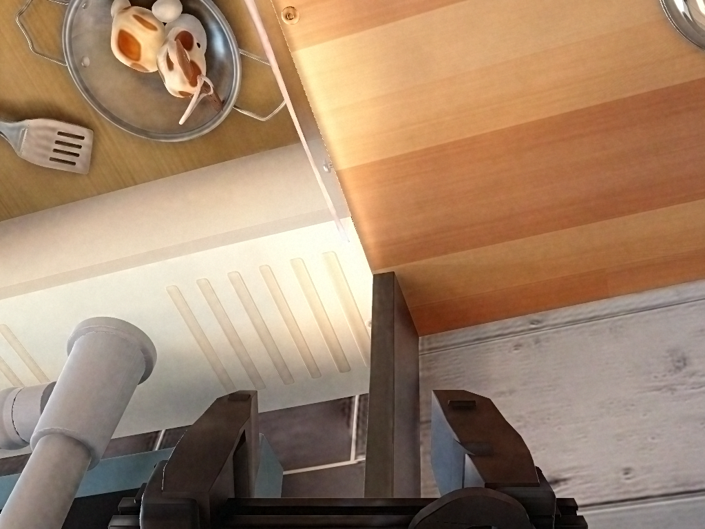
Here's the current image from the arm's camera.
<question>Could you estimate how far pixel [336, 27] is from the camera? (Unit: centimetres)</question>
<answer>It's roughly 29.3cm from the lens.</answer>
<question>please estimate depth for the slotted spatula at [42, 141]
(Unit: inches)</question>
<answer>About 17.2in from the camera.</answer>
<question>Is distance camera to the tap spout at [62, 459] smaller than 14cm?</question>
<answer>No</answer>
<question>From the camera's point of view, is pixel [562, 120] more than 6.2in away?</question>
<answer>Yes</answer>
